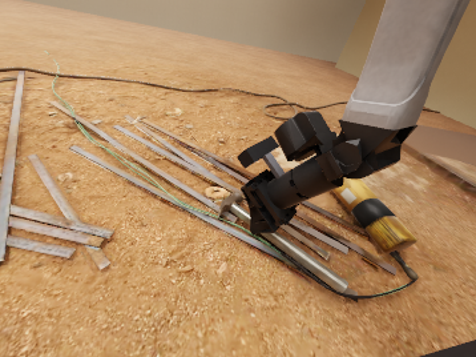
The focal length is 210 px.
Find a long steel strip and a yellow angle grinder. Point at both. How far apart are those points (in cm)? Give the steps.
Long steel strip: at (232, 232), depth ~ 42.8 cm
Yellow angle grinder: at (394, 231), depth ~ 43.0 cm
Gap in the image plane ~ 33.9 cm
Depth gap = 43.0 - 42.8 = 0.2 cm
Total distance = sqrt(gap in the image plane**2 + depth gap**2) = sqrt(33.9**2 + 0.2**2) = 33.9 cm
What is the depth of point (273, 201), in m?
0.358
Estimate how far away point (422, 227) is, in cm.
55.1
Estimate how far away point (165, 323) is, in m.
0.298
